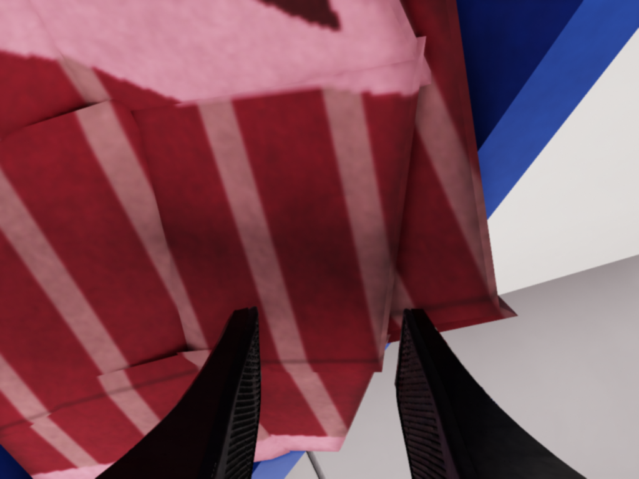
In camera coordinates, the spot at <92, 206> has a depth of 5.7 inches.
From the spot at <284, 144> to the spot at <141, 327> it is 2.6 inches.
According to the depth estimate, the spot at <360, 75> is 4.8 inches from the camera.
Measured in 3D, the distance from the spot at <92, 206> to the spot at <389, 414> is 12.1 inches.
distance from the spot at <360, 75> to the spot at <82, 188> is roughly 2.6 inches
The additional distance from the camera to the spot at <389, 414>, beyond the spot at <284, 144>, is 11.0 inches.
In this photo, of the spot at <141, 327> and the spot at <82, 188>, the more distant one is the spot at <141, 327>.
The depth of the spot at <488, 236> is 5.4 inches.
